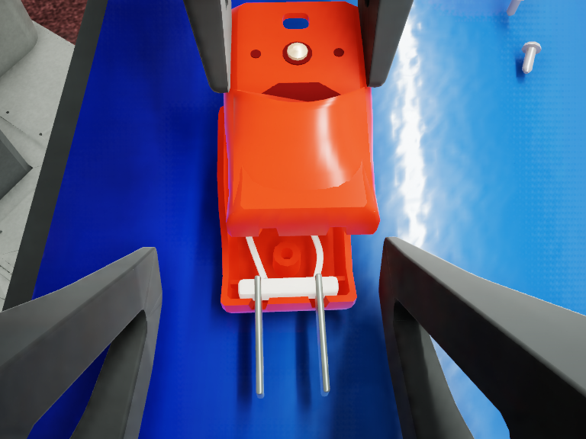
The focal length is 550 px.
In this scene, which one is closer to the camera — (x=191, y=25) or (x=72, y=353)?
(x=72, y=353)

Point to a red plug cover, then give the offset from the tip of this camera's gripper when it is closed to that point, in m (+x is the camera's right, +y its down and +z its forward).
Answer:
(271,111), offset (0.001, -0.031, -0.019)

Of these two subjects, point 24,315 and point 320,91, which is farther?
point 320,91

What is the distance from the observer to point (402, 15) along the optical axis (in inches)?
3.86

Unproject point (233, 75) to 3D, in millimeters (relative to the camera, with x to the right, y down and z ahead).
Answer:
(-12, -29, 110)

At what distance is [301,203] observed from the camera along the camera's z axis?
0.10 meters

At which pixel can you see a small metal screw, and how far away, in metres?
(536,48), 0.154 metres

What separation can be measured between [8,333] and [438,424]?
0.228ft

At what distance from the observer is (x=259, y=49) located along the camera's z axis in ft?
0.37

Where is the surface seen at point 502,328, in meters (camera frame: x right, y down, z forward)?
(0.023, 0.012, 0.061)

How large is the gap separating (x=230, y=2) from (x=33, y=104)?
0.75m

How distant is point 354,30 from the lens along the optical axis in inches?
4.52

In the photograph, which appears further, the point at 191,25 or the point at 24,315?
the point at 191,25

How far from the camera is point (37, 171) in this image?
720 mm

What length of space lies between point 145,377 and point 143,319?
0.038 ft

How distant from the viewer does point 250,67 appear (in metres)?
0.11

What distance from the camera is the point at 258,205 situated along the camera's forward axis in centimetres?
9.8

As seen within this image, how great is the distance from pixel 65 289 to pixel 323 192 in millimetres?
46

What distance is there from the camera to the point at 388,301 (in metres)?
0.11
